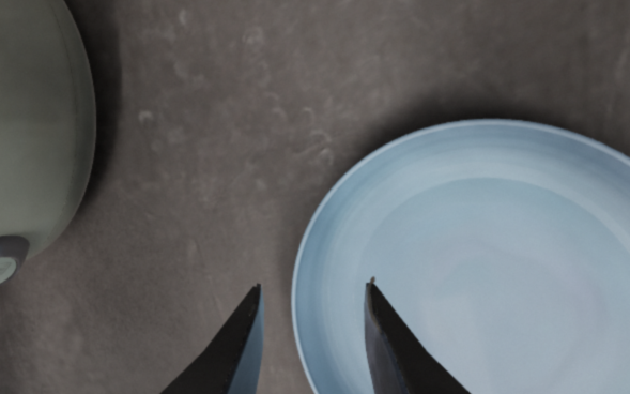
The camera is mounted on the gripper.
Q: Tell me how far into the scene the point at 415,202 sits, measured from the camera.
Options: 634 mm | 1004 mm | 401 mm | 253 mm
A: 253 mm
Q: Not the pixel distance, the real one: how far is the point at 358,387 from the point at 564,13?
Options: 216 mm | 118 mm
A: 216 mm
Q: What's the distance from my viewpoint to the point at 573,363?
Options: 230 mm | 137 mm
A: 230 mm
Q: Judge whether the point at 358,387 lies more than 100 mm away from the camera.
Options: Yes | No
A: Yes
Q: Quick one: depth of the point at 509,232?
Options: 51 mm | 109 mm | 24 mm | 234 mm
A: 234 mm
